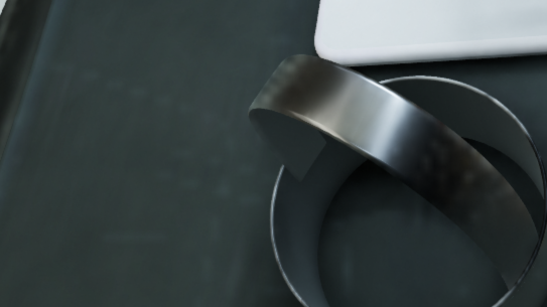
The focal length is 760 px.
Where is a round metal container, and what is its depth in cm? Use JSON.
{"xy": [289, 114], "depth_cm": 13.7}
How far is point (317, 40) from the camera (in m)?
0.234
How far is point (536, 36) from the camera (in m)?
0.212
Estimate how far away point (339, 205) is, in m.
0.215
